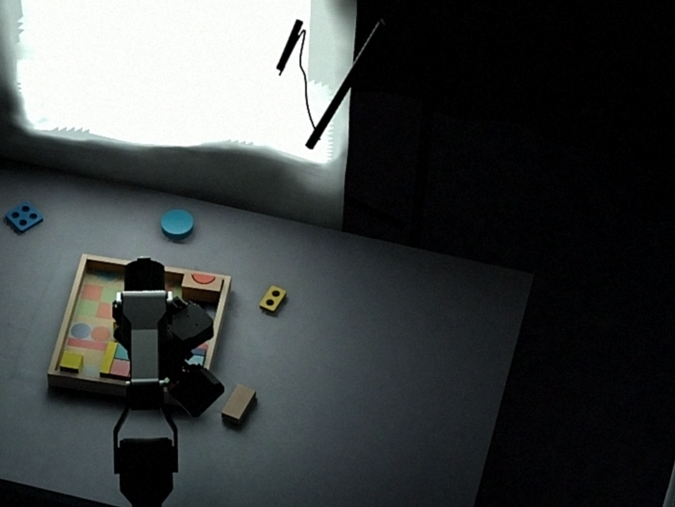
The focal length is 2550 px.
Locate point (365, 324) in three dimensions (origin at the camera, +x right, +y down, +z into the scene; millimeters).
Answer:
(43, 109, 3909)

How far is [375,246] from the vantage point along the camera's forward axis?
400.9 cm

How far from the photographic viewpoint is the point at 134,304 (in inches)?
135.53

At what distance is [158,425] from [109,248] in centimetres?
34.9

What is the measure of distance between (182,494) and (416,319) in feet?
1.58

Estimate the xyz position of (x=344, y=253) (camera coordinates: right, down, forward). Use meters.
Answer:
(0.011, 0.001, 3.997)

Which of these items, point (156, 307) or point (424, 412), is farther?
point (424, 412)

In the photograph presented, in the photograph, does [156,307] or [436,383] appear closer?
[156,307]

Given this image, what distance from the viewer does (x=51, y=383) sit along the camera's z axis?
3805 millimetres

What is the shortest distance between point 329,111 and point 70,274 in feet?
1.82

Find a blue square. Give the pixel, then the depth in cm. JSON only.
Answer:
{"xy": [21, 216], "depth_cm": 400.6}

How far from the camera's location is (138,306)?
11.282ft

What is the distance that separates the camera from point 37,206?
4032mm

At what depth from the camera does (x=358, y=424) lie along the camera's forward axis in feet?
12.43

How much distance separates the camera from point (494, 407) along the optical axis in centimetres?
382.0

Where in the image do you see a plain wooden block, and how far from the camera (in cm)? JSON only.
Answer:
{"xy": [235, 403], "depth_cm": 378.6}

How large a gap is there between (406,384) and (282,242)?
0.33m

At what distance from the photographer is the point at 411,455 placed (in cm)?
375.7
